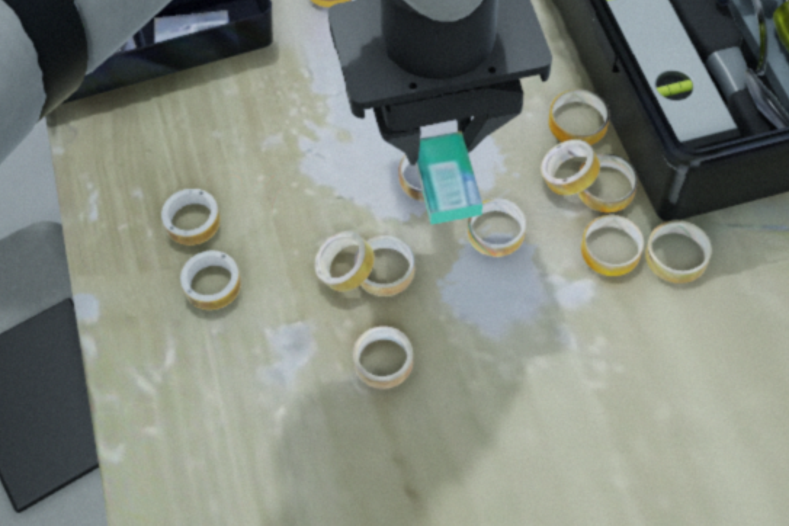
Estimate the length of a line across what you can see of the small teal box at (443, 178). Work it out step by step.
True size: about 3.1 cm
Edge pixels: (420, 184), (473, 171)
Apparent size = sqrt((473 - 420)^2 + (184 - 171)^2) = 55 px
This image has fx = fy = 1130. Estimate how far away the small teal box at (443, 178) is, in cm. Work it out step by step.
Depth = focal length * true size / apparent size = 1130 * 3.1 / 55 = 63.7 cm
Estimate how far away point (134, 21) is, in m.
0.346
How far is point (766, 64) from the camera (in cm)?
74.4
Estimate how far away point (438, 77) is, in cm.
54.8
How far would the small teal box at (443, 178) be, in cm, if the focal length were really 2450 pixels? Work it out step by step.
Depth = focal length * true size / apparent size = 2450 * 3.1 / 55 = 138.1 cm
